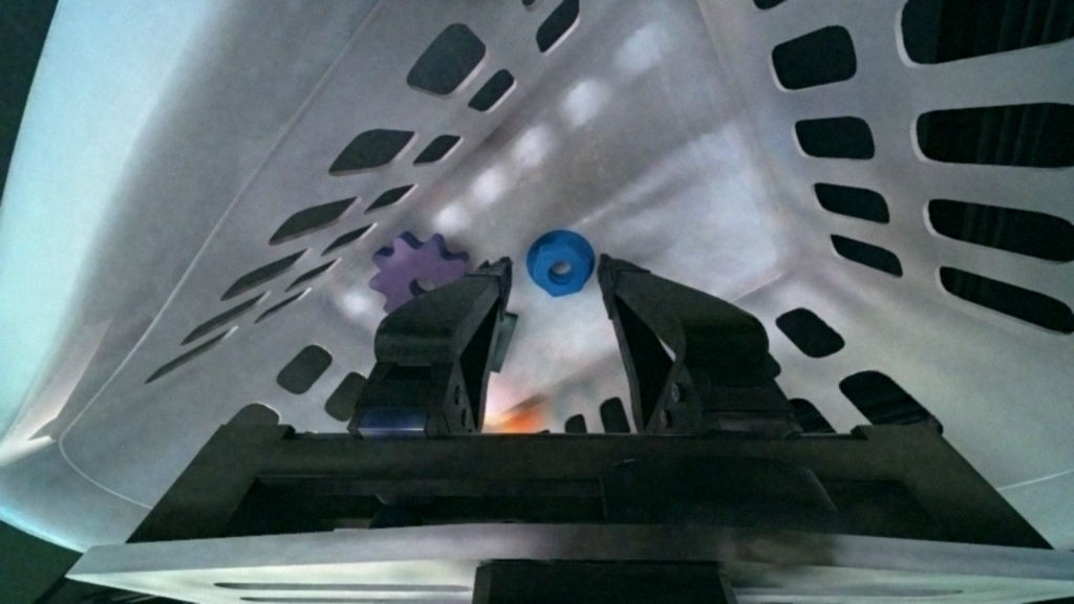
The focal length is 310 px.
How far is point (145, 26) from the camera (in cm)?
2.9
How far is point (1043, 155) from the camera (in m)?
0.125
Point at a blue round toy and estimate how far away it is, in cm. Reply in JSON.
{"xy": [559, 243], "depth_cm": 14.7}
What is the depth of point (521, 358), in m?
0.195
